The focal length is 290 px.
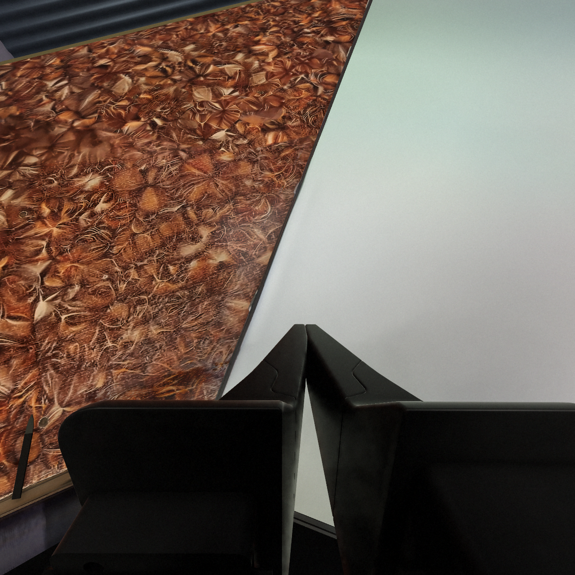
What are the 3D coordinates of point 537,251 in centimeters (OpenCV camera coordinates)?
(28.8, -4.2, 32.8)

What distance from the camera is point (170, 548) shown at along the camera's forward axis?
34 millimetres

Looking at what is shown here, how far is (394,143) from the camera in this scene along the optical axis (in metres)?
0.400

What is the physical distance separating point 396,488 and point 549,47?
74.8 cm

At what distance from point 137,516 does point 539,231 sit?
1.472 ft

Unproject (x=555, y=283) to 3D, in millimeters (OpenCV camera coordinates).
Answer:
(293, -4, 312)

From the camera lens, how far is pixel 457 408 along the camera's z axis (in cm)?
3.5

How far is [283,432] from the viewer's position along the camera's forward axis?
0.038 meters

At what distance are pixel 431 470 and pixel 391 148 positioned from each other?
0.439 m

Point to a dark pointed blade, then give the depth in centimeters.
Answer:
[15,490], 29.2 centimeters

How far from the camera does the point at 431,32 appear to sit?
0.504 meters

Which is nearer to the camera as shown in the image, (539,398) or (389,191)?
(539,398)

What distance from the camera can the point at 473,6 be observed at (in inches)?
21.03

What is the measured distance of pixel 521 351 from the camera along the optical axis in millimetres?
284

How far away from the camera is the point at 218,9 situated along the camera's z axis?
64.3 centimetres

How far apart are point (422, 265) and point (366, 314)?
9.0 cm

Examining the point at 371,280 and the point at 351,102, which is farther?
the point at 351,102

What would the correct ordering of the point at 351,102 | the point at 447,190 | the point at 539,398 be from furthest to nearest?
the point at 351,102 > the point at 447,190 > the point at 539,398
